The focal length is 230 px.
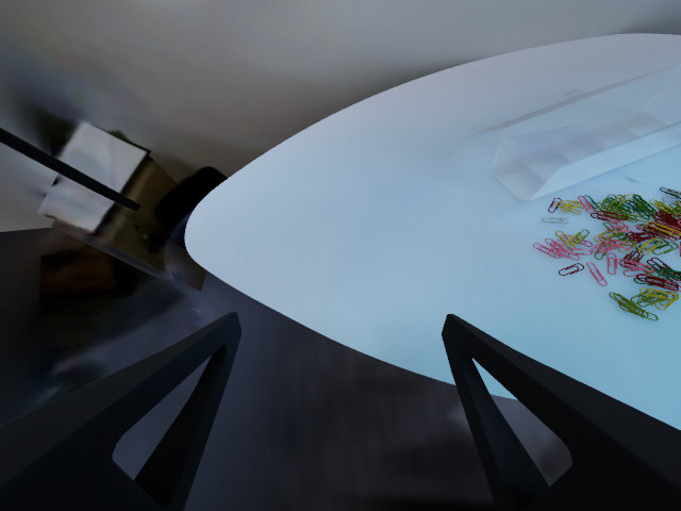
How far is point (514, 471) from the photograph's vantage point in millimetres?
76

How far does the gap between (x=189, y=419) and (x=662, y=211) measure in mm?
474

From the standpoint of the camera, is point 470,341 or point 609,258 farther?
point 609,258

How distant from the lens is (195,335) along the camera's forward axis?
8.4 centimetres

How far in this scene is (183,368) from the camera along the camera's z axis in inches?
2.92

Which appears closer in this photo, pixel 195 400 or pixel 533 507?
pixel 533 507

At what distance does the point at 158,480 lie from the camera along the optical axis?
74 mm

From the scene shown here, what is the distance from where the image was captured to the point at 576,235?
267 millimetres

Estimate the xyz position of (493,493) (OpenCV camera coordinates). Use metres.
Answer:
(0.052, 0.081, 0.079)

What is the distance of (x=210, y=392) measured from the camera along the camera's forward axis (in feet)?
0.296

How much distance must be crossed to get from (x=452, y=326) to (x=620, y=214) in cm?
34.4

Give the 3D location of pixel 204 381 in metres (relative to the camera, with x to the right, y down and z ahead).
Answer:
(-0.054, 0.051, 0.093)

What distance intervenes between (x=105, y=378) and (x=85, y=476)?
0.021m

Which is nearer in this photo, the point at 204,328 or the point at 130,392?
the point at 130,392

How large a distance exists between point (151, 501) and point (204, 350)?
39 mm

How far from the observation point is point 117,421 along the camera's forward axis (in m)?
0.054

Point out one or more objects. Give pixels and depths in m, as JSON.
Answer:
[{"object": "clear plastic organizer", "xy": [654, 105], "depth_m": 0.307}]

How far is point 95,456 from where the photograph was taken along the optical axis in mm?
49
